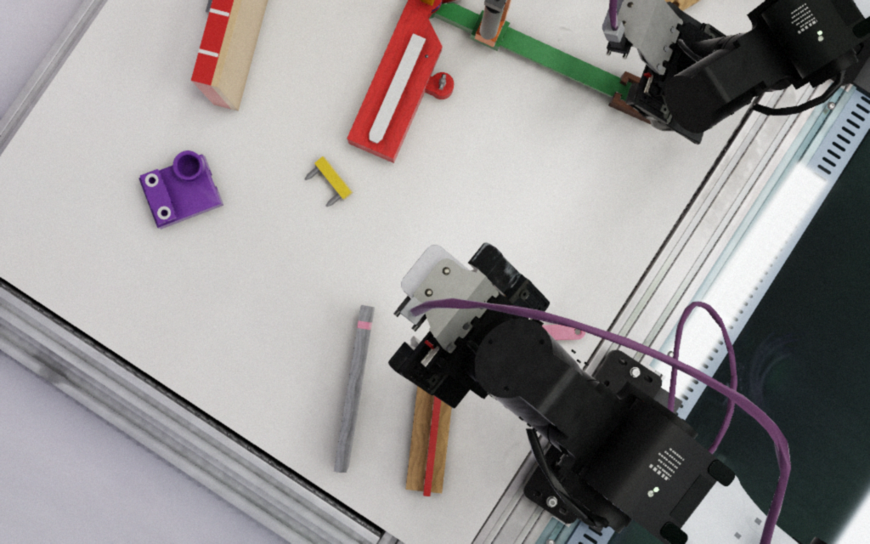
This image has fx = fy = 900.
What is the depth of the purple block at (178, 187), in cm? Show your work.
True size ≈ 7.8 cm
Opposite edges: (147, 199), (212, 175)
Size in the image = √((212 - 147)² + (199 - 175)²) = 69 px
Distance from the camera = focal length · true size / size in the image = 900 · 7.8 / 69 = 101.7 cm
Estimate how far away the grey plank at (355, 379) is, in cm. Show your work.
True size ≈ 18.7 cm
Opposite edges: (340, 472), (367, 306)
Size in the image = √((367 - 340)² + (472 - 306)²) = 168 px
Distance from the camera = focal length · true size / size in the image = 900 · 18.7 / 168 = 100.2 cm
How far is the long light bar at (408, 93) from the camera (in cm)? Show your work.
True size ≈ 15.8 cm
Opposite edges: (380, 157), (435, 33)
Size in the image = √((435 - 380)² + (157 - 33)²) = 136 px
Distance from the camera = focal length · true size / size in the image = 900 · 15.8 / 136 = 104.6 cm
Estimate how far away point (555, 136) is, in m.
1.072
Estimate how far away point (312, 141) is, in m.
1.065
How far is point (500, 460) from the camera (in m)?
1.051
